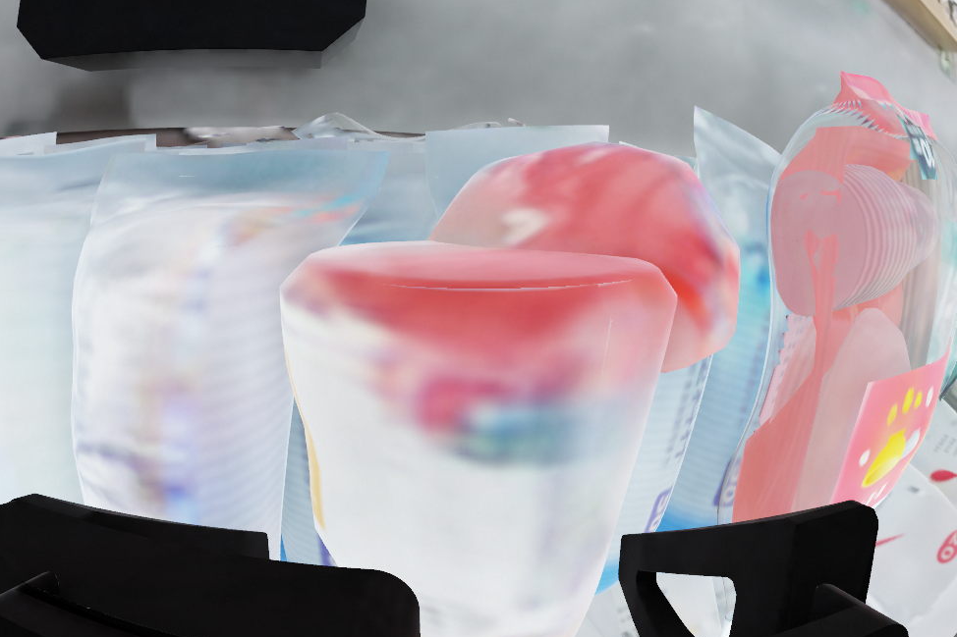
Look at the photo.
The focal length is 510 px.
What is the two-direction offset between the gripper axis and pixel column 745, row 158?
154 millimeters to the right and 153 millimeters up.
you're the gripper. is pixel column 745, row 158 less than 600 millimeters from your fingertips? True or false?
True.
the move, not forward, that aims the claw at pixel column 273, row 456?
52 millimeters to the left and 26 millimeters up.
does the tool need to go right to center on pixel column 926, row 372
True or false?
True.
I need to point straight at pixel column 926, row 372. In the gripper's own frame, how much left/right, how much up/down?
216 millimeters to the right and 40 millimeters up.
